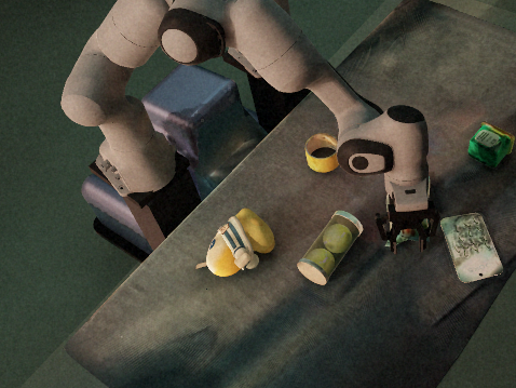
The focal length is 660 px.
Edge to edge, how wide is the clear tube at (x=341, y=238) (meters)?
0.07
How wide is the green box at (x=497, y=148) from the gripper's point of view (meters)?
0.09
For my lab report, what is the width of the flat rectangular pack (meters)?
0.10
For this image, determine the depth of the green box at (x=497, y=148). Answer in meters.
1.52
